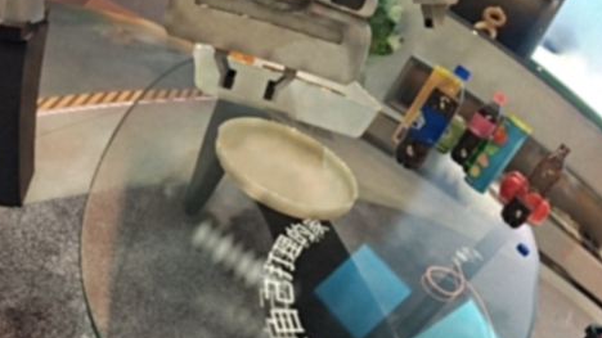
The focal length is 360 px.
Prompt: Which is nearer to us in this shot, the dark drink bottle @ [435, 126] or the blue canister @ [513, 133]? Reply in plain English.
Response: the dark drink bottle

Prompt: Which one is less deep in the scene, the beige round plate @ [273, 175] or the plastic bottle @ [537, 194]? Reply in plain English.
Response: That would be the beige round plate.

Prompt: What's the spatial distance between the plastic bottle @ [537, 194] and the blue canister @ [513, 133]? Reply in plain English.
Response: Best guess: 15.7 centimeters.

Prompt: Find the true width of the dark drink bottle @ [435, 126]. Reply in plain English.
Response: Just about 6.2 centimeters.

